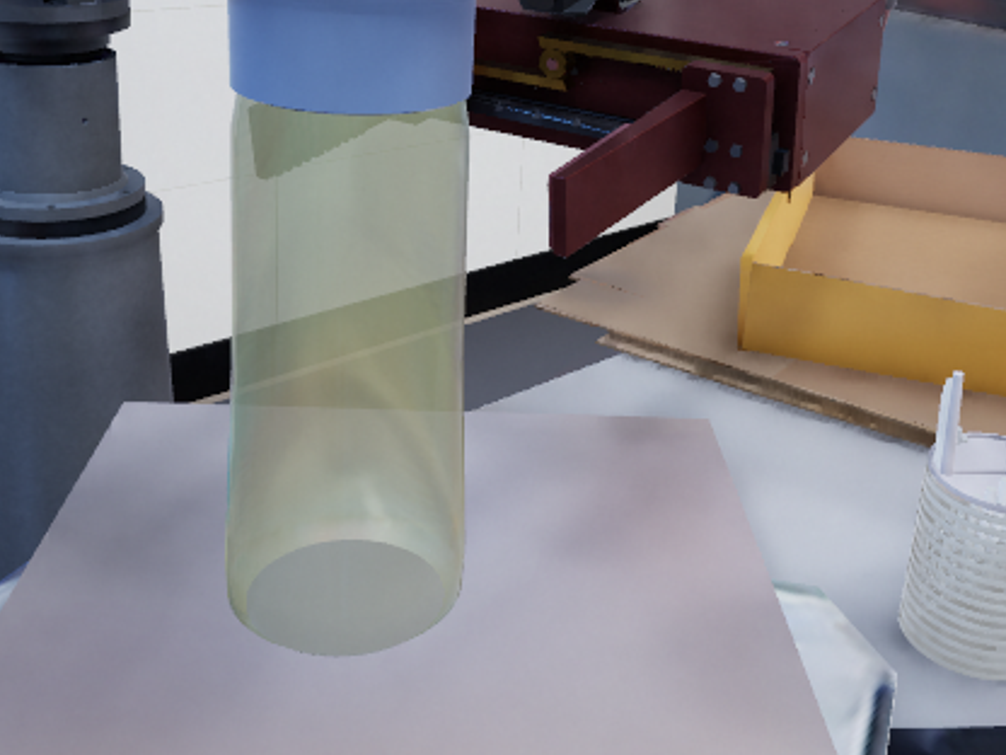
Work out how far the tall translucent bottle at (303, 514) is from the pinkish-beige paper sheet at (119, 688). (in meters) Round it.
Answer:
The distance is about 0.06 metres.
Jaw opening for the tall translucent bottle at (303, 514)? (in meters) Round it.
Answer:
The tall translucent bottle at (303, 514): about 0.06 metres.
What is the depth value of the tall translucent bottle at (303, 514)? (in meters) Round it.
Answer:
Roughly 0.32 metres from the viewpoint.
